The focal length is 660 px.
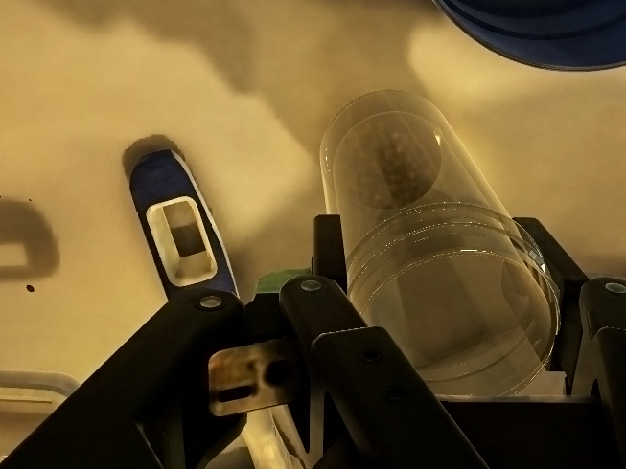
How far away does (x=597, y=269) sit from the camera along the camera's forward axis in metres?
0.262

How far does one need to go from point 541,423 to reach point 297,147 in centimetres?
15.3

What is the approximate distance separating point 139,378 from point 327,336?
0.028 meters

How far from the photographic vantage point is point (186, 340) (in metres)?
0.107

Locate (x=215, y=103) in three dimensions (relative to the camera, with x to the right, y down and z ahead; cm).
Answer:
(-3.3, -4.4, 22.2)

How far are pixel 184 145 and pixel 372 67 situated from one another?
7.0cm

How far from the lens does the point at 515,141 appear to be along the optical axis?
0.768 feet

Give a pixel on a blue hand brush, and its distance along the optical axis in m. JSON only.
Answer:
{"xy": [165, 167], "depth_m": 0.218}

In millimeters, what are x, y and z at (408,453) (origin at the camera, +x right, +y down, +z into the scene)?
(11, 25, 77)

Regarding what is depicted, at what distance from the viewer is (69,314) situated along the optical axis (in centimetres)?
25.8

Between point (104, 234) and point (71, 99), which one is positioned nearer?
point (71, 99)

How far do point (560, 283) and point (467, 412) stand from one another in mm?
50

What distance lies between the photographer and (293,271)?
140mm

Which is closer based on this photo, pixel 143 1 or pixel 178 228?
pixel 143 1

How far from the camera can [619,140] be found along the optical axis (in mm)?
236

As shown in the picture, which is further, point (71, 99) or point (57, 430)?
point (71, 99)

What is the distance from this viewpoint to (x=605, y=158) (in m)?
0.239

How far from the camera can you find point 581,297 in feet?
0.410
